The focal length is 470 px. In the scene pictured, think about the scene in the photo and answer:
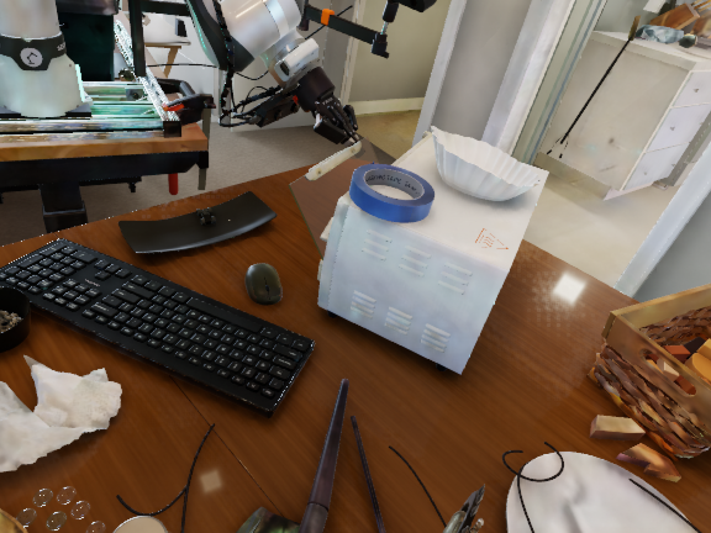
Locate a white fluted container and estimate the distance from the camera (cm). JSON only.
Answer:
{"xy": [498, 180], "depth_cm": 62.5}

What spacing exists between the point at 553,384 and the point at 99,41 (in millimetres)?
1164

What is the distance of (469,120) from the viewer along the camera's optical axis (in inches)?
101.84

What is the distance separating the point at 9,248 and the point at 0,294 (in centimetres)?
15.2

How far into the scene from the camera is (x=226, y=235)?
2.715ft

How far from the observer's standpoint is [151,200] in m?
2.265

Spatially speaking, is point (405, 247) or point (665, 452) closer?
point (405, 247)

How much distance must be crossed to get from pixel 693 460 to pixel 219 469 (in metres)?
0.599

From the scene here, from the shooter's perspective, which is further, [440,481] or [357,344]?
[357,344]

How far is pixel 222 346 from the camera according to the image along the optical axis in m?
0.606

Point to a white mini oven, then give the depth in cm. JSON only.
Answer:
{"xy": [412, 273], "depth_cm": 59.2}

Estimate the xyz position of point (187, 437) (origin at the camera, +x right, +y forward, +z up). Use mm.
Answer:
(-189, 519, -192)

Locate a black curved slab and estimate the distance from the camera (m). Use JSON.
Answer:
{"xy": [188, 231], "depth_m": 0.823}

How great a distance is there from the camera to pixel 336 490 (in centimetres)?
50.4

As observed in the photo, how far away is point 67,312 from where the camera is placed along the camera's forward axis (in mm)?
601

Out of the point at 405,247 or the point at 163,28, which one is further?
the point at 163,28

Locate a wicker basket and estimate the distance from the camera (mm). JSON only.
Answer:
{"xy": [623, 338], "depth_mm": 631}

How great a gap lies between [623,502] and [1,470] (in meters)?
0.649

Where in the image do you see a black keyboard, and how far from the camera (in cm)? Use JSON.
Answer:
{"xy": [112, 299], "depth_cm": 63.3}

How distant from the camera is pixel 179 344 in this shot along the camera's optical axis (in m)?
0.591

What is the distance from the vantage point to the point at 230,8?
0.718m

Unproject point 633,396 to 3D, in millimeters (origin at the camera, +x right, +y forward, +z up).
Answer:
(375, 649, -176)
